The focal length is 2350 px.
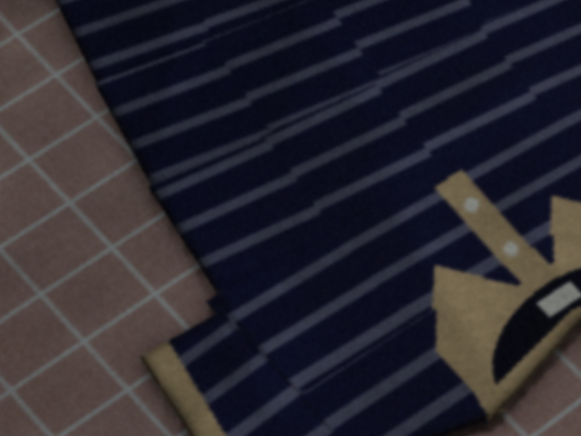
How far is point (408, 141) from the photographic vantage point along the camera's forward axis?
1.310 m

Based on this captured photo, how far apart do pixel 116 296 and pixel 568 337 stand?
0.793 ft

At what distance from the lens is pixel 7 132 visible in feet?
4.343

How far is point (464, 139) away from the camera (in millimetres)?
1310

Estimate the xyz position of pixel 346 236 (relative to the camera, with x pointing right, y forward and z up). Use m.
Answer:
(0.030, 1.273, -0.010)

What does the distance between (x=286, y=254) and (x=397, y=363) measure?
0.091m

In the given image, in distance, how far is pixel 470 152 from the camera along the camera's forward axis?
51.37 inches

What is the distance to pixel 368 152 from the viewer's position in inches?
51.40

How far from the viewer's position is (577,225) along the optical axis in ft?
4.180

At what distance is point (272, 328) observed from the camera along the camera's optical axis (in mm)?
1239

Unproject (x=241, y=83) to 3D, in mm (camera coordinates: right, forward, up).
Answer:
(-28, 1335, 77)

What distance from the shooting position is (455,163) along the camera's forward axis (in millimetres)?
1300

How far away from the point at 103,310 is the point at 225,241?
0.077 m
